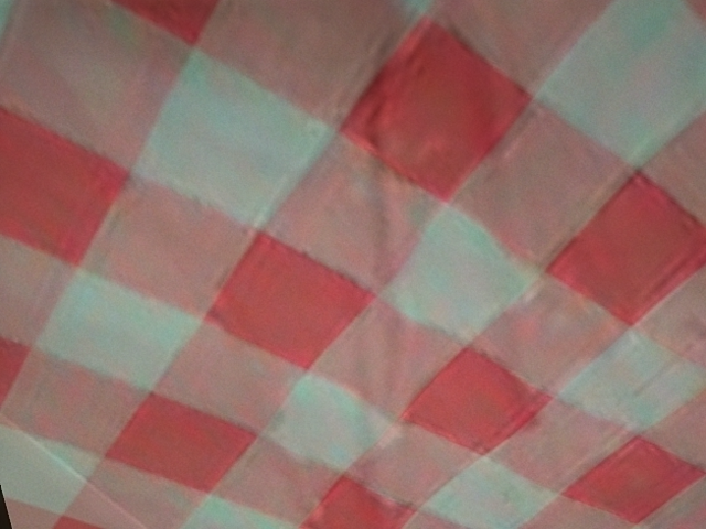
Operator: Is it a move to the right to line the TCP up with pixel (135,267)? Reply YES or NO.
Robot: NO
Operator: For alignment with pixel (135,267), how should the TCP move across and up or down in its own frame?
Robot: Go 59 mm to the left and 31 mm down.
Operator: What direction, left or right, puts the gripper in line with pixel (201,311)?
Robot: My answer: left.
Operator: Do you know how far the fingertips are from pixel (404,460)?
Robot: 152 mm from the fingertips.
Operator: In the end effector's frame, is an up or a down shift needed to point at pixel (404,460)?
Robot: For pointing at pixel (404,460), the required vertical shift in the gripper frame is down.
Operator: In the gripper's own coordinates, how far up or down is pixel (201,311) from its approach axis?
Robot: The up/down offset of pixel (201,311) from the tool axis, in gripper coordinates, is 44 mm down.
